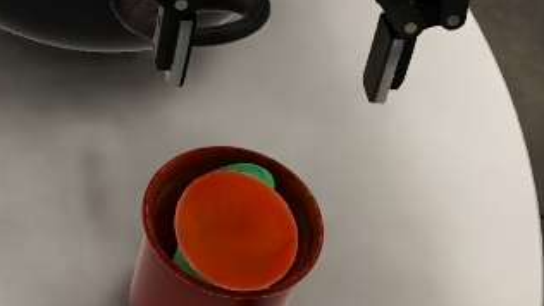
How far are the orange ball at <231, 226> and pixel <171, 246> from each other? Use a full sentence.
Pixel <171, 246> lies at a distance from the orange ball at <231, 226> of about 5.3 inches.
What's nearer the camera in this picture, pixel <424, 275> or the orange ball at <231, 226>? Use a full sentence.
Of pixel <424, 275> and the orange ball at <231, 226>, the one in front from the camera's view is the orange ball at <231, 226>.
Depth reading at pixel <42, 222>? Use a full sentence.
From the viewpoint of this photo, pixel <42, 222> is 32.6 inches away.
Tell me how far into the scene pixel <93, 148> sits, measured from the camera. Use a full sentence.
The camera is separated from pixel <93, 148> by 34.1 inches.
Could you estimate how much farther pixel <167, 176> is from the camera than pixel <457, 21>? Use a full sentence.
The front-to-back separation from pixel <457, 21> back to pixel <167, 176> is 4.5 inches.
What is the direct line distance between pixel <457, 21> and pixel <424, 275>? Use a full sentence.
The actual distance between pixel <457, 21> and pixel <424, 275> is close to 9.6 inches.
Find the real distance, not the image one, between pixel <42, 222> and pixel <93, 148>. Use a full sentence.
Pixel <42, 222> and pixel <93, 148> sit about 2.4 inches from each other.
